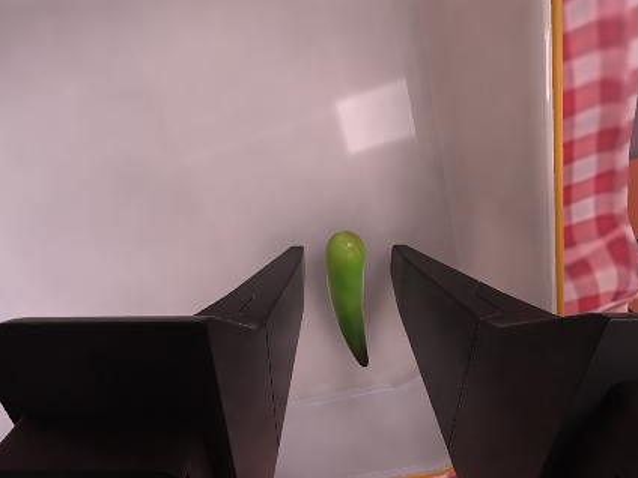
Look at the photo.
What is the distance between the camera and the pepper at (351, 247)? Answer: 10.0 cm
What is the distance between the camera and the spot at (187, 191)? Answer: 10.6 cm
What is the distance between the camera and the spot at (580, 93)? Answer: 9.8 cm
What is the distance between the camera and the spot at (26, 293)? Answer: 12.4 cm
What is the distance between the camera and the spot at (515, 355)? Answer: 5.2 cm
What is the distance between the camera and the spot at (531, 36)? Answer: 6.2 cm
